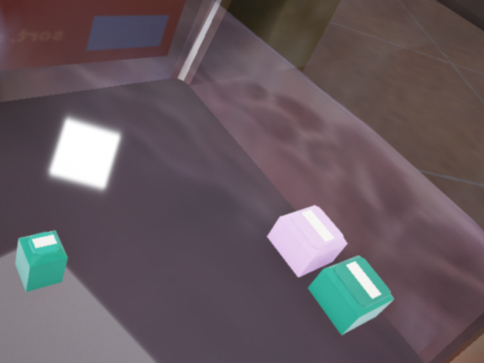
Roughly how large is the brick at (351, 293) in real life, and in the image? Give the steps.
Physical size ≈ 1.9 cm
Endpoints: (331, 265), (370, 319)
Apparent size = √((370 − 331)² + (319 − 265)²) = 67 px
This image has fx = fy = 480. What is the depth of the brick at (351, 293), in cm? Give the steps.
Depth = focal length × physical size / apparent size = 480 × 1.9 / 67 = 13.6 cm
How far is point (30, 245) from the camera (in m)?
0.101
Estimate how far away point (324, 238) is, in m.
0.138
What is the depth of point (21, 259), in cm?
10.4
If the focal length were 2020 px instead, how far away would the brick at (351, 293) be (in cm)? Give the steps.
Depth = focal length × physical size / apparent size = 2020 × 1.9 / 67 = 57.3 cm
